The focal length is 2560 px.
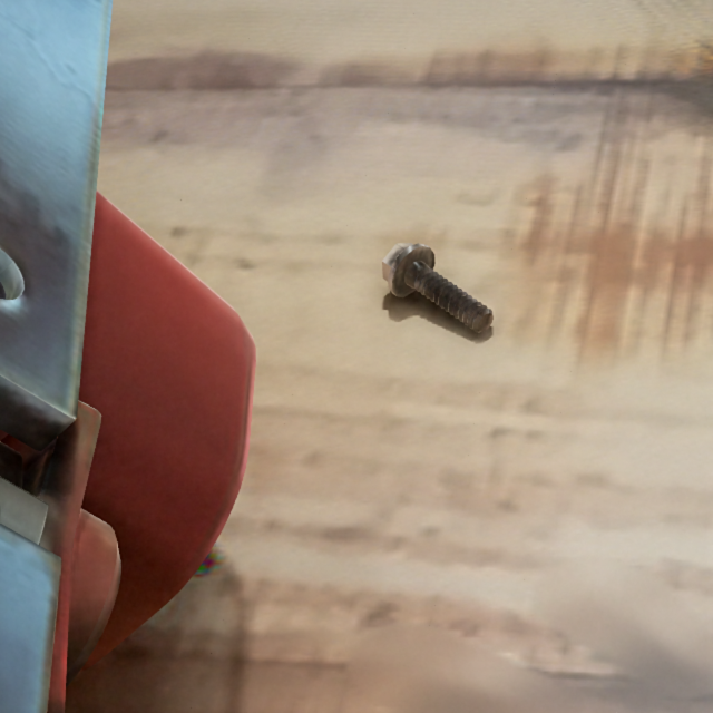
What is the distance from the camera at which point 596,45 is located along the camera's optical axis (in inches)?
24.48

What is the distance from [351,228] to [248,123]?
0.182 ft

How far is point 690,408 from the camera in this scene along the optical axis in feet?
1.662

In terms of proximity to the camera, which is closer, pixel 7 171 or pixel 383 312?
pixel 7 171

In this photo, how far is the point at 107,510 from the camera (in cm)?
43.2

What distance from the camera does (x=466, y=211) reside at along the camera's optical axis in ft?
1.876

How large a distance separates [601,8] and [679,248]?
107mm

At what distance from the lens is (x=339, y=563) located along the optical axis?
48.3 cm

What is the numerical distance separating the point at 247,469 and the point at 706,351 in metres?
0.096

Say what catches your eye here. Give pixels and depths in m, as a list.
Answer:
- bolt (399, 272): 0.543 m

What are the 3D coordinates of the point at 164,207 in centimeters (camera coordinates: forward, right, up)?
(58.9, -4.4, 3.4)

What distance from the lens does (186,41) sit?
2.129 feet

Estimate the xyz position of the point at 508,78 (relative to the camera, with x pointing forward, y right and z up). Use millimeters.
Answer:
(615, 37, 67)

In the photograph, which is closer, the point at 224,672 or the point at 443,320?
the point at 224,672

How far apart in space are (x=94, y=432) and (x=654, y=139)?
22.4 centimetres

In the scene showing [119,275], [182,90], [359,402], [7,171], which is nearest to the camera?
[7,171]

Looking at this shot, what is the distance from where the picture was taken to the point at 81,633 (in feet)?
1.256

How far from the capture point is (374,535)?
0.488m
